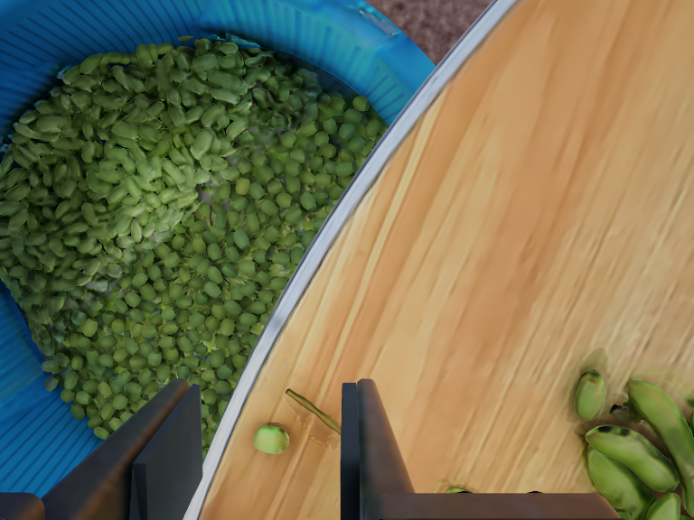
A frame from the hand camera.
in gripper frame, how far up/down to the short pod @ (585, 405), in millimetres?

down: 32

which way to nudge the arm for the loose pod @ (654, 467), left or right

right

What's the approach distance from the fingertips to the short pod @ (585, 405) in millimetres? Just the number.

117

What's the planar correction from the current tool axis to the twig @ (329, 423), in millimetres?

right: 9, down: 41

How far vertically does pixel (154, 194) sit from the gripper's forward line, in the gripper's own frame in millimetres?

up: 42

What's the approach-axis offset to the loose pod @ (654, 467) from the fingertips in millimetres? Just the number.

115

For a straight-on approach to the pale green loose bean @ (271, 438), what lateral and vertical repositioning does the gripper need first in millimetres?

left: 13, down: 45

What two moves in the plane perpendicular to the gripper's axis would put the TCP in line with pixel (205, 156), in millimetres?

left: 90, up: 70

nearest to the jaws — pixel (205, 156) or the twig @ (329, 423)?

twig @ (329, 423)

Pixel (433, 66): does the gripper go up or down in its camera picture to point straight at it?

up

